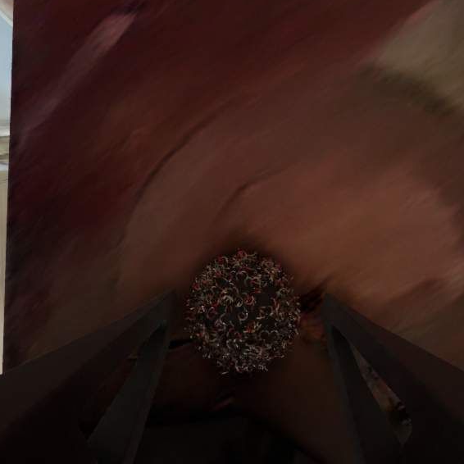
**Question:** How much do the fingers need to go left or right to get in line with the surface at [274, 200]?
**Answer:** right by 14 millimeters

**Question:** Find the gripper-frame vertical offset from the pointing axis to the surface at [433, 70].
**Answer:** up by 112 millimeters

**Question:** Are the gripper fingertips closer than 90 millimeters to the surface at [365, 44]? (yes/no)
**Answer:** no

**Question:** Distance from the jaw tips to the surface at [433, 70] along the approach axis?
**Answer:** approximately 84 millimeters

**Question:** Depth estimate for the surface at [274, 200], please.
**Answer:** approximately 133 millimeters

**Question:** How far left/right must the TCP travel to sit in line with the surface at [433, 70]?
**Answer:** right by 116 millimeters

